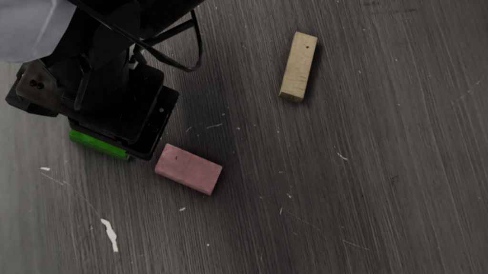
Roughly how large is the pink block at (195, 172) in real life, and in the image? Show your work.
Actual size: about 5.9 cm
Edges: (160, 157), (216, 181)
Size in pixels = sqrt((216 - 160)^2 + (181 - 157)^2) = 61 px
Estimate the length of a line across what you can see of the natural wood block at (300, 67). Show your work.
Actual size: about 2.6 cm
Edges: (286, 64), (310, 70)
Size in pixels = sqrt((310 - 286)^2 + (70 - 64)^2) = 25 px
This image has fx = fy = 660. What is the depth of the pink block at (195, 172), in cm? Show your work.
Depth = focal length * actual size / size in pixels = 660 * 5.9 / 61 = 63.8 cm
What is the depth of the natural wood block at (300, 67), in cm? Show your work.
Depth = focal length * actual size / size in pixels = 660 * 2.6 / 25 = 68.6 cm
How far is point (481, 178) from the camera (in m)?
0.704
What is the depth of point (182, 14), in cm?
46.7
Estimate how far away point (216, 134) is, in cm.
67.3
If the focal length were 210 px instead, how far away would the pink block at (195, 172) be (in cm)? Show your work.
Depth = focal length * actual size / size in pixels = 210 * 5.9 / 61 = 20.3 cm
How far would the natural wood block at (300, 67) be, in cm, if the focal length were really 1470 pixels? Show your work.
Depth = focal length * actual size / size in pixels = 1470 * 2.6 / 25 = 152.9 cm
